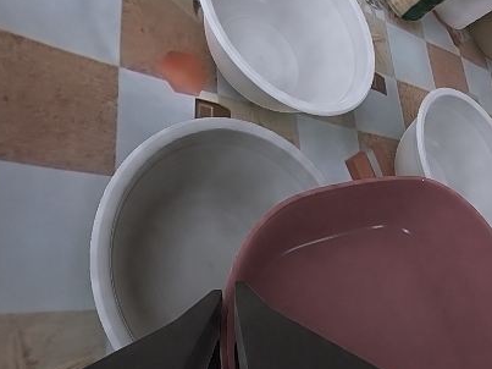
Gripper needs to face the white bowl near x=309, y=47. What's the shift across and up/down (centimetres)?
5.7cm right / 8.9cm up
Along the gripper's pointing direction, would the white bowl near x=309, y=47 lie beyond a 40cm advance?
nope
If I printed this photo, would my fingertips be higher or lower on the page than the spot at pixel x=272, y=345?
higher
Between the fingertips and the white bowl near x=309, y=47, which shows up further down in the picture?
the fingertips
